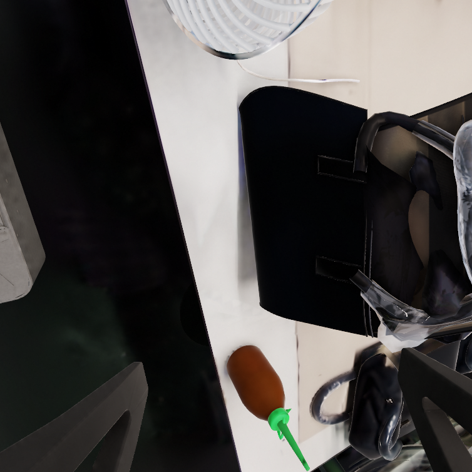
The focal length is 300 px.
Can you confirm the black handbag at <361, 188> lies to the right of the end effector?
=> yes
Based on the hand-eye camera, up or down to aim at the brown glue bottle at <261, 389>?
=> down
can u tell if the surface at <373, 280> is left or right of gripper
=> right
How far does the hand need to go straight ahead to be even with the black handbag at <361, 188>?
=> ~208 mm
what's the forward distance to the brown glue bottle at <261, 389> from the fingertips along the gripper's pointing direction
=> ~212 mm
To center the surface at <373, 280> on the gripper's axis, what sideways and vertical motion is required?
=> 106 mm to the right; 56 mm down
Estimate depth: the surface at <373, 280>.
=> ~277 mm
